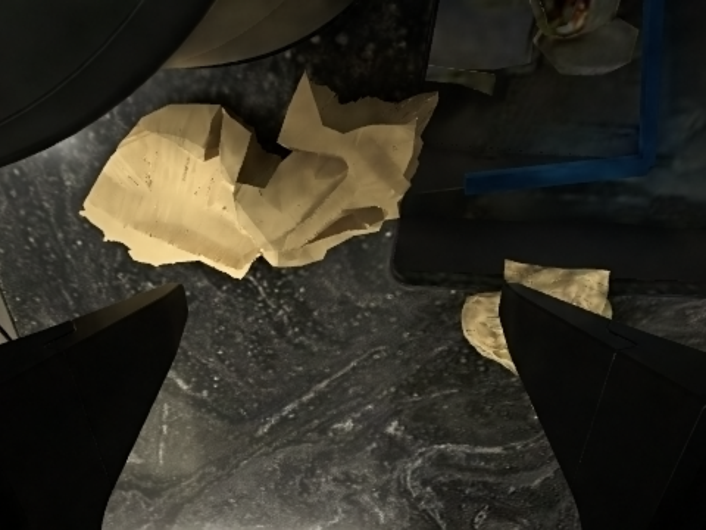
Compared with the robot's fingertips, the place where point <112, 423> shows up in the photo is lower.
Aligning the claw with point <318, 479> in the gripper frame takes 1.9 centimetres left and 22.8 centimetres down.
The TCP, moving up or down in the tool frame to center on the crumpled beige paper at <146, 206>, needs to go 1.1 centimetres down.
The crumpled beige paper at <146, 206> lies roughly 11.3 centimetres from the fingertips.
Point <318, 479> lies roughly 25.6 centimetres from the fingertips.
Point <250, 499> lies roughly 28.3 centimetres from the fingertips.
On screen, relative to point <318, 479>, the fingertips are higher.
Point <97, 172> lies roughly 12.9 centimetres from the fingertips.
